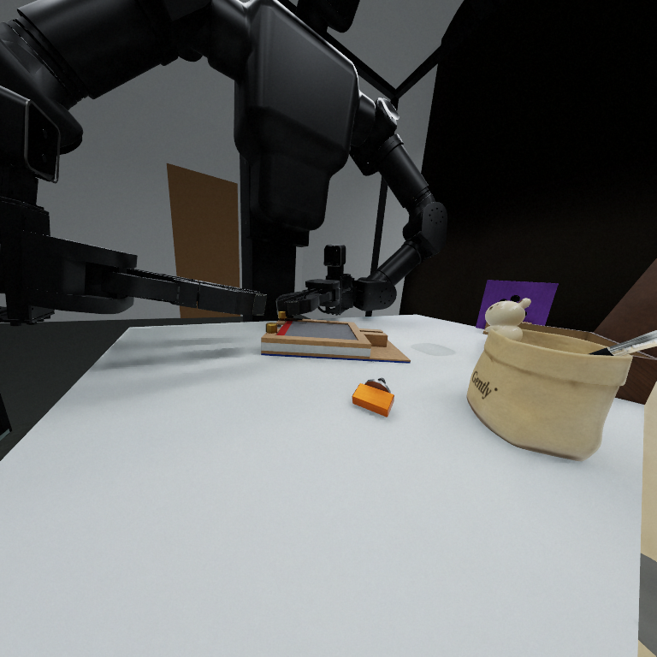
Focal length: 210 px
[request] Guess how far the wooden-framed board at (367, 342) is from the lens. (Unit: centimeters)
[reply] 28.6 centimetres
[request] Give your best guess for how wide the knob is. (Unit: centimeters)
[reply] 3.3 centimetres
[request] Measure the straight-line distance from the wooden-framed board at (367, 342) to the tan container at (506, 393). (Unit: centimeters)
[reply] 15.7 centimetres
[request] Can you tell how far the tan container is from the camera in centimeters?
[reply] 15.1 centimetres
